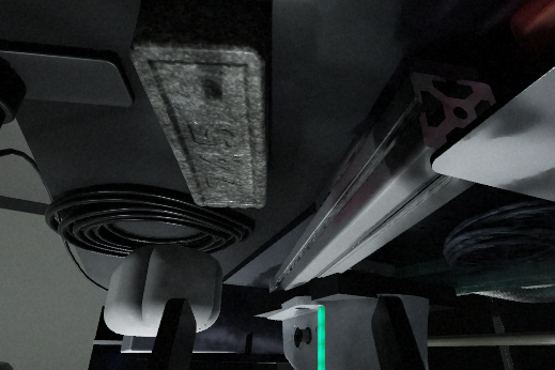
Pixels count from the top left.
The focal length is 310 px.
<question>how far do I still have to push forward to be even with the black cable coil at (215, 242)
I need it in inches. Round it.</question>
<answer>around 6 inches</answer>
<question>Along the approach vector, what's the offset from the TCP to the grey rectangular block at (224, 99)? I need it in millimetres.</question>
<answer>around 66 millimetres</answer>
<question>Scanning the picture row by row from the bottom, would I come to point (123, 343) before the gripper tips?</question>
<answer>yes</answer>
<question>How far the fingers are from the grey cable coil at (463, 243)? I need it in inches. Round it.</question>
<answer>around 9 inches</answer>
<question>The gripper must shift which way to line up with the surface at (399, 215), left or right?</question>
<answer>right</answer>
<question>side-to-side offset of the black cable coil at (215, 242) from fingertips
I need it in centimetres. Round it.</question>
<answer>left: 7 centimetres</answer>
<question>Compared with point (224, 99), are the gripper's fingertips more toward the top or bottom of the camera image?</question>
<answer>bottom</answer>
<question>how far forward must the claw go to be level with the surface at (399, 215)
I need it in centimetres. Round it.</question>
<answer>around 6 centimetres</answer>
